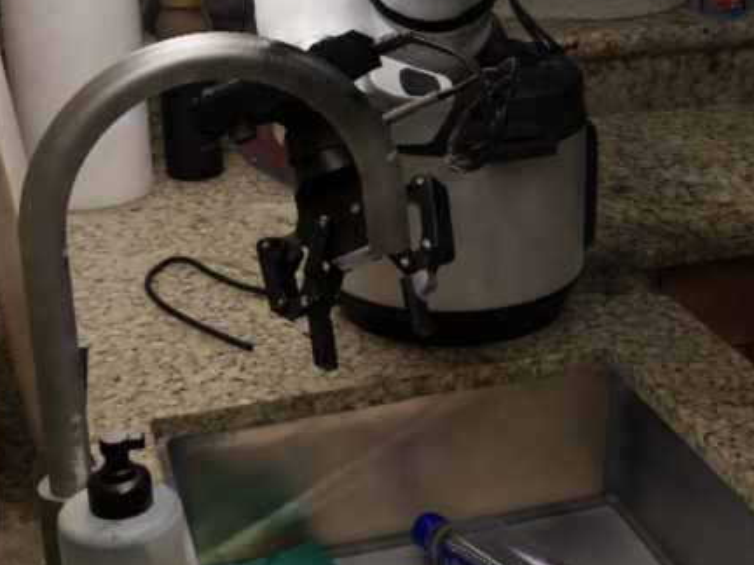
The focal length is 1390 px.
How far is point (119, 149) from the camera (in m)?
1.52
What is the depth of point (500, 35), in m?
1.15
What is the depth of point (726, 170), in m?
1.67
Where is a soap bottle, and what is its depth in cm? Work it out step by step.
Position in the image: (119, 520)
Edge pixels: (59, 543), (184, 533)
Apparent size = √((184 − 59)² + (543 − 533)²) = 125 px
True size ≈ 5.7 cm
Distance = focal length × true size ÷ apparent size = 1390 × 5.7 ÷ 125 = 63.4 cm
